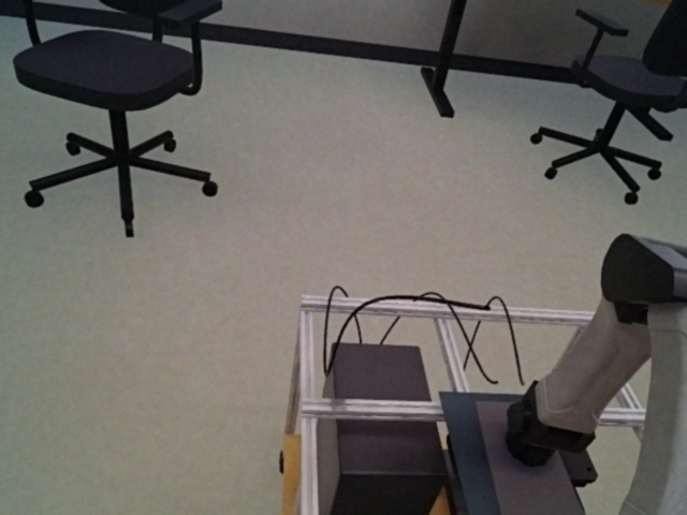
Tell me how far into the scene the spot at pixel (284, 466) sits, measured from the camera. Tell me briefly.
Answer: 1.097 meters or so.
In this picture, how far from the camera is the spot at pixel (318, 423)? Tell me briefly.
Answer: It's roughly 1.088 meters from the lens.
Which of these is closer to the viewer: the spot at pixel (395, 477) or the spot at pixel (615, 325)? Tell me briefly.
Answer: Pretty sure it's the spot at pixel (615, 325).
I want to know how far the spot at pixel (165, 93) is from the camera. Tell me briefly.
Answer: 1.694 meters, roughly.
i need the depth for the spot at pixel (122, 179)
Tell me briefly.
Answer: About 1.889 meters.
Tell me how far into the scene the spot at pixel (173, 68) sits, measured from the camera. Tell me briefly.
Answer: 1.776 meters or so.
